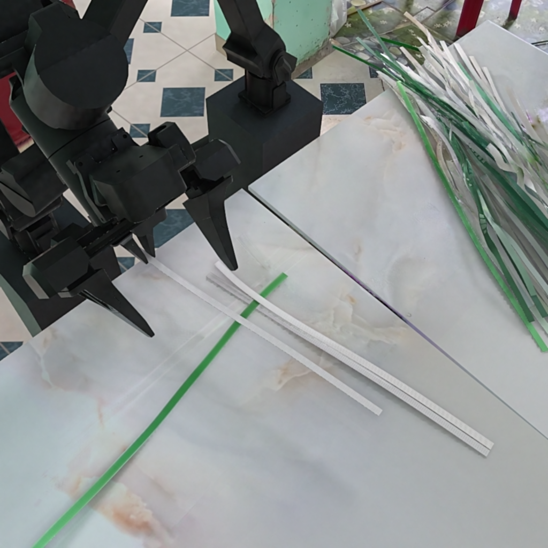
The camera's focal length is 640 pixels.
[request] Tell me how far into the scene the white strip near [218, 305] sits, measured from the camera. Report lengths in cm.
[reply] about 80.5 centimetres
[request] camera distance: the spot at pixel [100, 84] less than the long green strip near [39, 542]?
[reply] yes
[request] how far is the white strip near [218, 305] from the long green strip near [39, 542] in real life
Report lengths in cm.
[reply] about 32.7 centimetres
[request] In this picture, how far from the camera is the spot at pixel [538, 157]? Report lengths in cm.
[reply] about 99.8 centimetres
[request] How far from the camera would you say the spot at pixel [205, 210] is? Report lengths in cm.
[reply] about 52.8 centimetres
